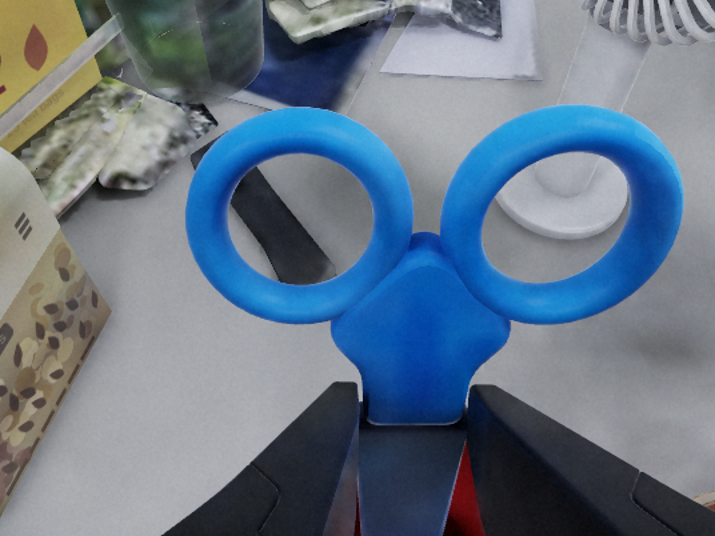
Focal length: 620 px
Q: Please compare the blue scissors at 415,370 and pixel 548,155 and say which is nearer to the camera. Answer in a sentence.
A: Pixel 548,155 is closer to the camera.
Q: So how much further back is pixel 455,506 than pixel 572,442, then (inches)? Tell me briefly.
A: About 5.8 inches.
Q: How far off is pixel 266,532 from whoever took this picture (inches)? Answer in a sentence.
A: It's roughly 2.2 inches from the lens.
Q: What distance separates the blue scissors at 415,370 from pixel 548,155 (inches)? Tell me briefly.
A: About 1.5 inches.
Q: How much distance separates the camera from pixel 360,176 (inches)? Tell me briefly.
A: Around 2.9 inches.
